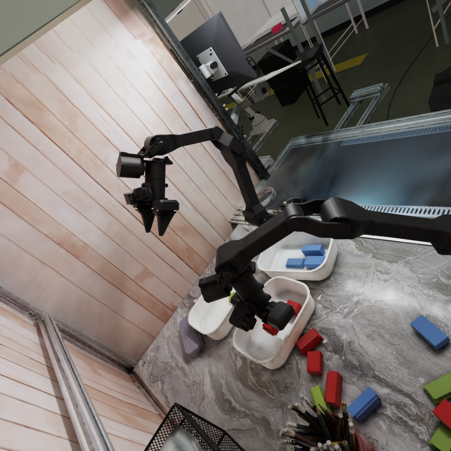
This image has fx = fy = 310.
In the real world, how long is the blue rectangular block at (370, 397) in centimeters? Digits only. -> 6.3
The black wire basket at (204, 435) and the red rectangular block at (337, 386): which one is nearer to the camera? -> black wire basket
